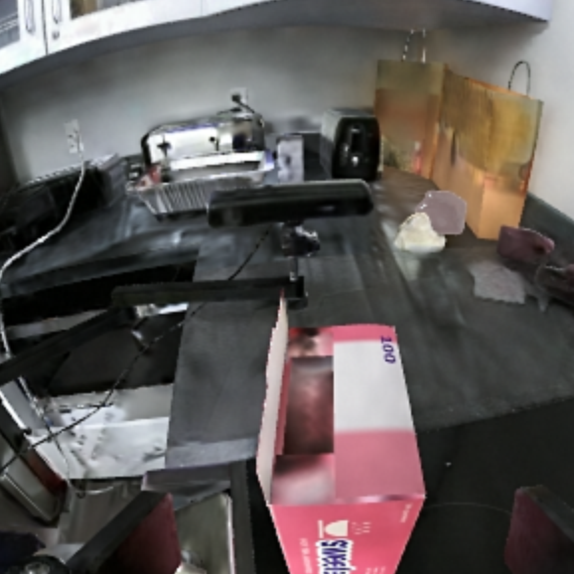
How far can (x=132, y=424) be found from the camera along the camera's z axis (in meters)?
1.043

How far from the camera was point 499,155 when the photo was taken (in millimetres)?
637

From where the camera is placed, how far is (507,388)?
1.252ft

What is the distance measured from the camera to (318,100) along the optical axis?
1.196 m

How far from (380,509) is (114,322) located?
0.434 metres

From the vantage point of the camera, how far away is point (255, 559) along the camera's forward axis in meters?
0.249

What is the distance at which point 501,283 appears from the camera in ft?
1.879

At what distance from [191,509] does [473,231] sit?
2.348ft

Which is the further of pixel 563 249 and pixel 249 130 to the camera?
pixel 249 130

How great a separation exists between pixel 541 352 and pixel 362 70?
1.076 meters

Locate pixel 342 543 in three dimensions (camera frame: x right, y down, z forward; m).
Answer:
(0.026, 0.127, 0.166)

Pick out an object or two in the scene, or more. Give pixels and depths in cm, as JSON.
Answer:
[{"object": "dark maroon packet", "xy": [523, 247], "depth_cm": 60.8}, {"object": "pink sweetener box", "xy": [334, 533], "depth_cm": 15.9}, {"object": "paper bag", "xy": [467, 142], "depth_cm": 76.2}, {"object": "toaster", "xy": [187, 138], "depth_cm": 102.8}, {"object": "foil tray", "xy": [187, 189], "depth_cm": 83.3}]

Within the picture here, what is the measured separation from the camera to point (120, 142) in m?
1.195

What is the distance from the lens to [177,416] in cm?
39.2

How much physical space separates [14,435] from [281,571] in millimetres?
1172

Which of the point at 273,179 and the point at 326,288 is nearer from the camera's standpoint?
the point at 326,288

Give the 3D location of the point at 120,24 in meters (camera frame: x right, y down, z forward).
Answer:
(-0.377, -0.588, 0.697)

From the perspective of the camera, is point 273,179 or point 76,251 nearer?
point 76,251
